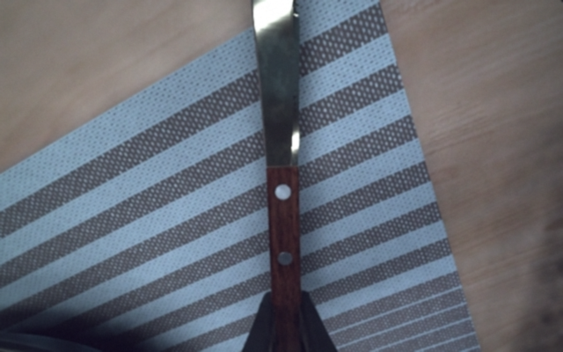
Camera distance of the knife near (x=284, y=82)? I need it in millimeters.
It's 61 millimeters away.

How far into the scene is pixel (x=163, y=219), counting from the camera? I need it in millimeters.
The camera is 92 millimeters from pixel (x=163, y=219).

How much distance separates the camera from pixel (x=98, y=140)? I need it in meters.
Around 0.082 meters.

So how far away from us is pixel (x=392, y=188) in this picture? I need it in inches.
3.5 inches from the camera.

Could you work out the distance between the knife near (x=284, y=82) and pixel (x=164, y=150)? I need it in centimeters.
It's about 6.2 centimeters.

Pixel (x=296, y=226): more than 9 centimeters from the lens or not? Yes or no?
no

